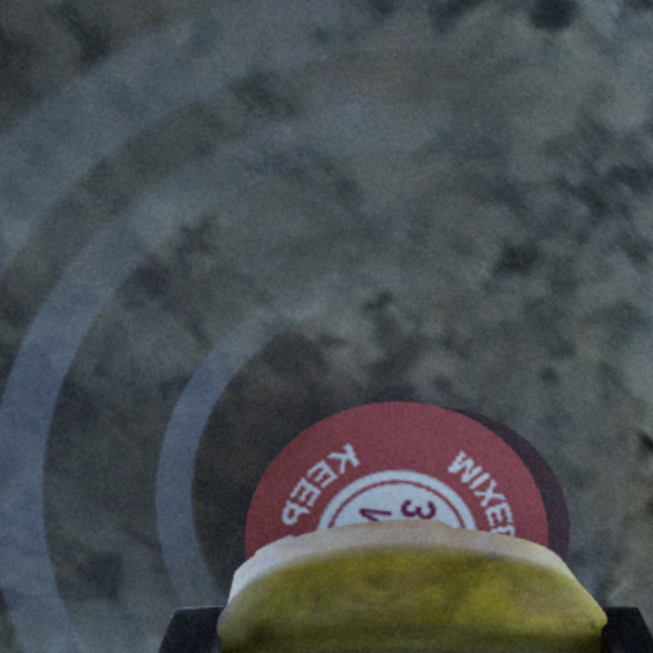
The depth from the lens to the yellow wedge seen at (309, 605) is 108 millimetres.
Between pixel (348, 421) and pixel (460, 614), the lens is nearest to pixel (460, 614).
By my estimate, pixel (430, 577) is 109 millimetres from the camera.
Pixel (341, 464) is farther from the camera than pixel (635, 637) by 38 millimetres.
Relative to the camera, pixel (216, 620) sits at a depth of 115 millimetres.
